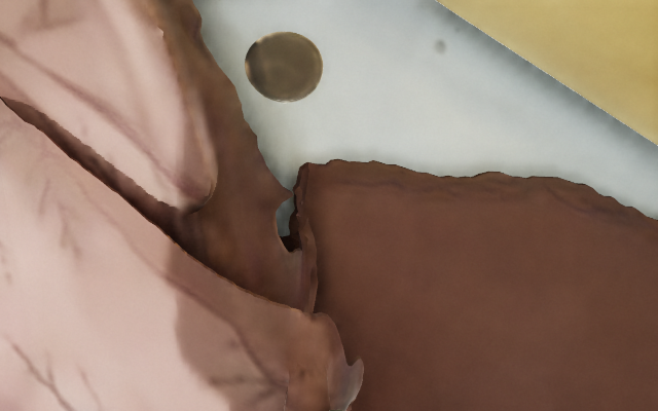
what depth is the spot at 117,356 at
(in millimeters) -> 129 millimeters
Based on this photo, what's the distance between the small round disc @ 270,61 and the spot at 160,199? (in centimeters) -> 7.3 centimeters
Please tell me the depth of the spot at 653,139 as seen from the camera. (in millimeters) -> 165 millimeters
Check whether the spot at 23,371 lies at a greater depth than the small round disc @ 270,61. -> nope
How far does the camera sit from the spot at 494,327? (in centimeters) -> 17.3 centimeters
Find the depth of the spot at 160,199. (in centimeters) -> 13.5 centimeters
